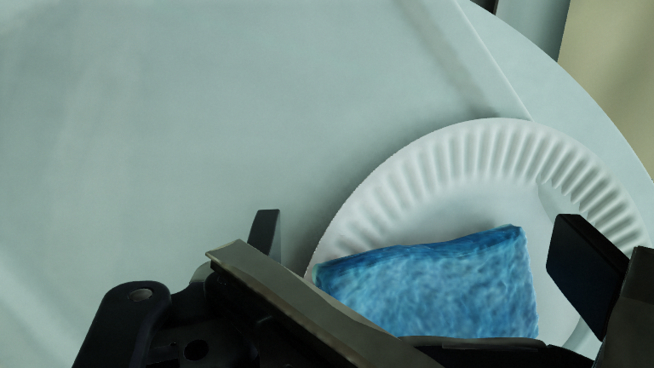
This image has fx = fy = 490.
When the surface at (424, 280) and the surface at (66, 48) are compared by camera distance, the farther is the surface at (424, 280).
When the surface at (216, 359) and the surface at (60, 142) are compared by camera distance, the farther is the surface at (60, 142).
When the surface at (289, 50) and the surface at (167, 296) are compared by camera distance, the farther is the surface at (289, 50).
